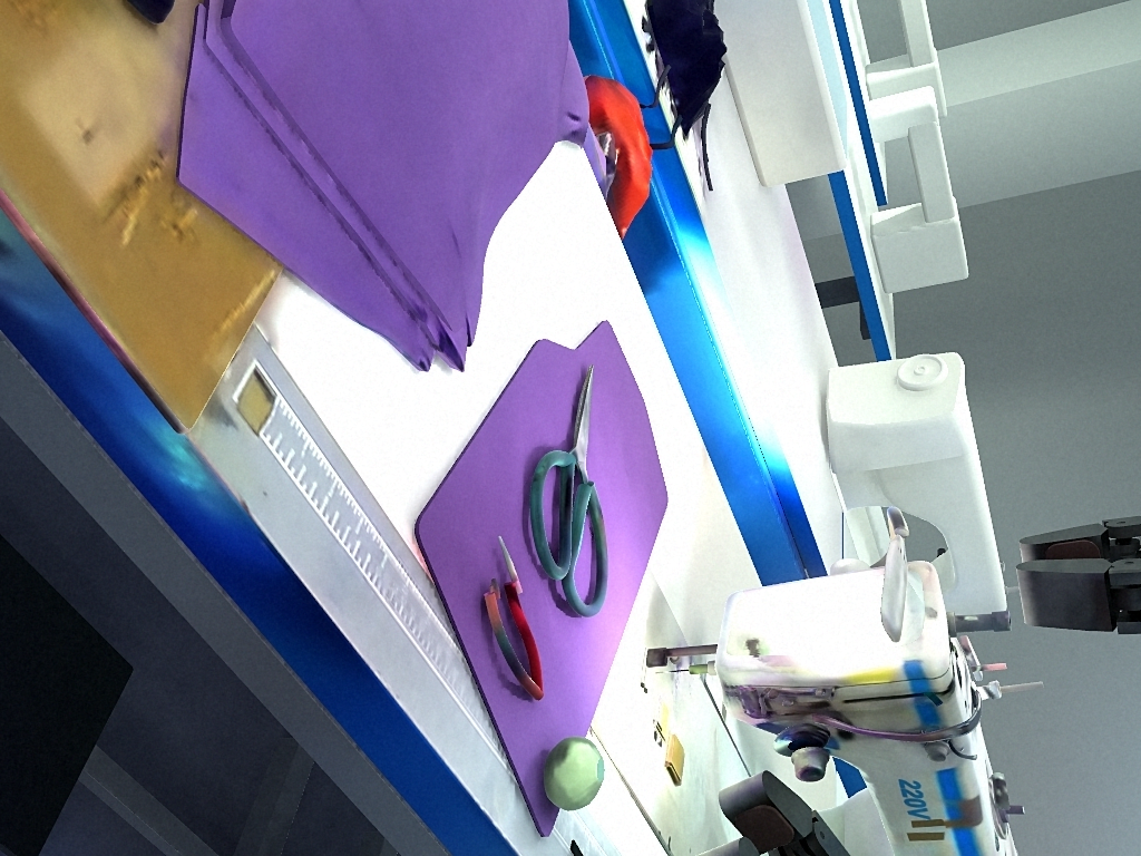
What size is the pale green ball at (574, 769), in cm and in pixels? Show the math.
True span: about 3.9 cm
Opposite edges: (574, 737), (574, 810)
Span in pixels = 810 - 737 = 73 px
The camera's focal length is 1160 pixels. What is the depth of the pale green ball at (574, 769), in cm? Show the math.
Depth = focal length * true span / span in pixels = 1160 * 3.9 / 73 = 62.0 cm
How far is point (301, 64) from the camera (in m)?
0.509
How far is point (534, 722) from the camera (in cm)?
65.3
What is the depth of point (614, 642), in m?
0.788
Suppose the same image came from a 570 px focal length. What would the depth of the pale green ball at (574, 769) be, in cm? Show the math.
Depth = focal length * true span / span in pixels = 570 * 3.9 / 73 = 30.5 cm
